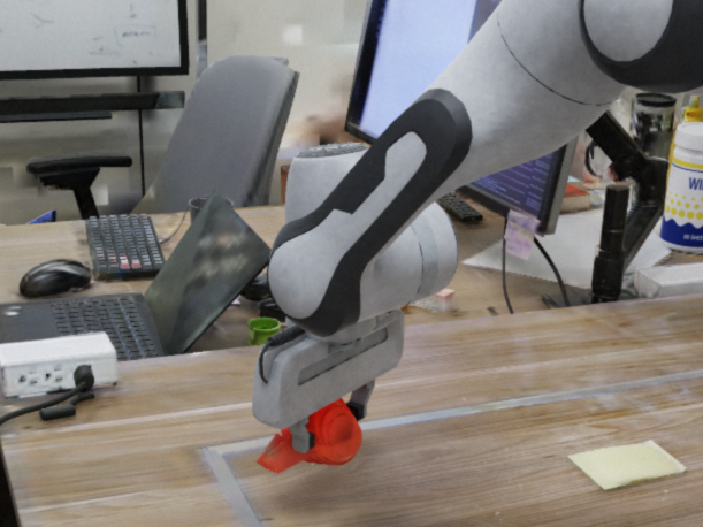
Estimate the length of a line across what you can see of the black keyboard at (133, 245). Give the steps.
Real size: about 12.1 cm
Endpoints: (89, 249), (159, 244)
Size in pixels = sqrt((159 - 89)^2 + (249 - 244)^2) = 70 px
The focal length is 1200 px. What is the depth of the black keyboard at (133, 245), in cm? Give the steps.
Depth = focal length * real size / size in pixels = 1200 * 12.1 / 70 = 207.4 cm
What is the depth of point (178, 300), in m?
1.726
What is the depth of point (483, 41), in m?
0.860
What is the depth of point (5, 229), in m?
2.191
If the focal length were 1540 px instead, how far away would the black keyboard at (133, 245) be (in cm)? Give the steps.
Depth = focal length * real size / size in pixels = 1540 * 12.1 / 70 = 266.2 cm
